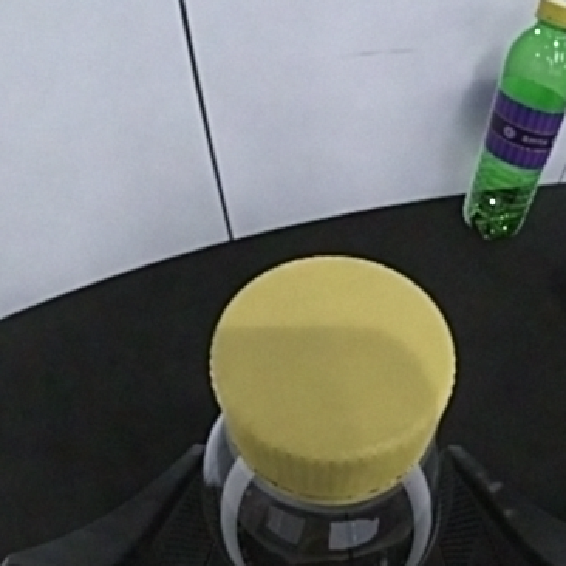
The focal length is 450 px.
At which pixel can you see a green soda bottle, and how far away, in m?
(509, 173), 0.354 m

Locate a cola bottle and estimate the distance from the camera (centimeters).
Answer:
(266, 545), 6.7 centimeters

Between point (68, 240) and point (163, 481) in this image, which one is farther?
point (68, 240)

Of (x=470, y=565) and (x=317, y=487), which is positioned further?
(x=470, y=565)

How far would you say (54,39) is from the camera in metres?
0.251

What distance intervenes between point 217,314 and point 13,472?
0.224 metres

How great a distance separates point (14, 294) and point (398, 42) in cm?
41.1

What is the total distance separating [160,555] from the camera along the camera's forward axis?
7.0cm

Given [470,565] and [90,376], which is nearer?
[470,565]

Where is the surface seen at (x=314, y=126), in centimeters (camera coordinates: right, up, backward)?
(2.5, 13.4, -36.8)

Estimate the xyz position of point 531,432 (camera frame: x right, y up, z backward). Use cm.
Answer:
(19.0, -10.7, -29.3)

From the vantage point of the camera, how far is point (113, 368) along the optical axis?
359 millimetres

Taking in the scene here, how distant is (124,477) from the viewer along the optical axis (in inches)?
11.73

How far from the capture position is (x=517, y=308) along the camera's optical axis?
36.6cm

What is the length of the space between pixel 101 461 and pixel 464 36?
1.473ft

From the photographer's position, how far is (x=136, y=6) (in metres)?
0.255

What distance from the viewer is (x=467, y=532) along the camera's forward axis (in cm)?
8.3

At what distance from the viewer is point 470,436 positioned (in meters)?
0.296

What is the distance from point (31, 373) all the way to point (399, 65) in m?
0.412
